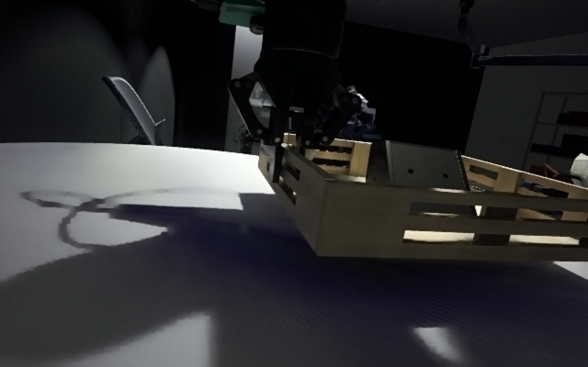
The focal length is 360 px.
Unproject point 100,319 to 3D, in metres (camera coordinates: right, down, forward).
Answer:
(-0.108, 0.076, 0.199)

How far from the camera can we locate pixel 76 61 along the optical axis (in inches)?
68.87

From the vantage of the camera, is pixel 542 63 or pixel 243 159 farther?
pixel 542 63

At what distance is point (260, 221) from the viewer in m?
0.390

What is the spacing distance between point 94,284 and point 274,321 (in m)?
0.119

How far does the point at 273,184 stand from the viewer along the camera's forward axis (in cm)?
38.9

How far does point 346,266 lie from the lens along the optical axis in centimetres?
30.8

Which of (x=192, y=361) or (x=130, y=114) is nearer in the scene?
(x=192, y=361)

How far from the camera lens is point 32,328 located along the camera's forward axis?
186 millimetres

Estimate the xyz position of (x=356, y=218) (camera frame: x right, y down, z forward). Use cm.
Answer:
(4.1, 2.3, 23.7)

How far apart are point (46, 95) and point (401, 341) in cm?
173.1

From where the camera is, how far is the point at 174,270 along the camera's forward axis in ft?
0.862

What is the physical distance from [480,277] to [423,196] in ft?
0.443

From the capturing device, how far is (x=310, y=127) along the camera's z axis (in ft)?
1.141

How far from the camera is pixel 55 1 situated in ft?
4.881

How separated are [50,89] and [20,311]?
1.651m

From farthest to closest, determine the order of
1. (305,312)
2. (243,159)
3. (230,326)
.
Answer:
(243,159)
(305,312)
(230,326)
